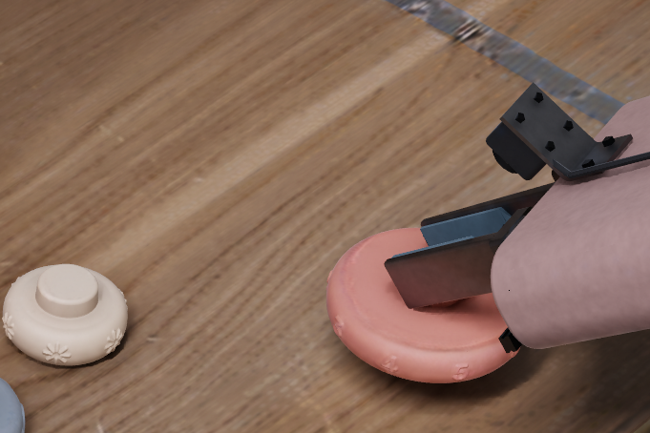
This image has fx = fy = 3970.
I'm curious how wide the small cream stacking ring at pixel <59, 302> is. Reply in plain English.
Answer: Probably around 0.05 metres.
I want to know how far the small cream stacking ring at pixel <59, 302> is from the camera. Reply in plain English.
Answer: Roughly 1.60 metres.
